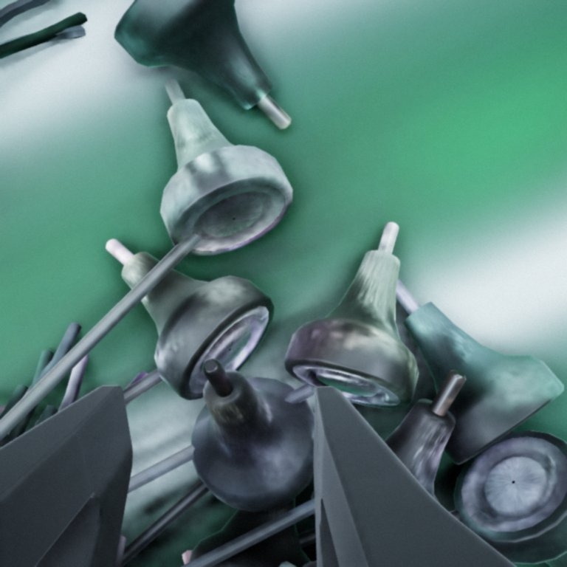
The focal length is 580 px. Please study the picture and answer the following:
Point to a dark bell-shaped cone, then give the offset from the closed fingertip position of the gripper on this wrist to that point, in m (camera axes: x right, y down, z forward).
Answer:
(249,455), offset (0.003, 0.012, 0.023)

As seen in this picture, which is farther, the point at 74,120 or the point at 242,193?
the point at 74,120

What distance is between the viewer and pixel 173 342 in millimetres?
106

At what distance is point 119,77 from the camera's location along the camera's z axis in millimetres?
132

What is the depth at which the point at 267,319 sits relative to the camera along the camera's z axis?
121 mm

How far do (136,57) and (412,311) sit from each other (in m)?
0.079

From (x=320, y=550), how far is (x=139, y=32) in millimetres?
99

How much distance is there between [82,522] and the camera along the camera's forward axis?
2.80 inches

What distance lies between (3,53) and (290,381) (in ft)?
0.312

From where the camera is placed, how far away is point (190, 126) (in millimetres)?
119

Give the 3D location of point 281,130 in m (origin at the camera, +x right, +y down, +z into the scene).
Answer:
(0.000, -0.035, 0.132)

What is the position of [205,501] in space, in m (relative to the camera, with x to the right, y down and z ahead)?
(-0.018, 0.049, 0.130)

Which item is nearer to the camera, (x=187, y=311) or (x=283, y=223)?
(x=187, y=311)

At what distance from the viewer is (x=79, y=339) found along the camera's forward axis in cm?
13.1

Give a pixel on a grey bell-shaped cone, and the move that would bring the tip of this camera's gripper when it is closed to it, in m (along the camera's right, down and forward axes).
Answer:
[319, 351], offset (0.016, -0.007, 0.023)

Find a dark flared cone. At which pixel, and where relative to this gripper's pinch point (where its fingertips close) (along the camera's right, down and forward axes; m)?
[205,49], offset (-0.007, -0.069, 0.037)

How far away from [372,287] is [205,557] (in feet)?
0.197

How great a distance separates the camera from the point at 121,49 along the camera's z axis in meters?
0.132

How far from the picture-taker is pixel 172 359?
10.6cm
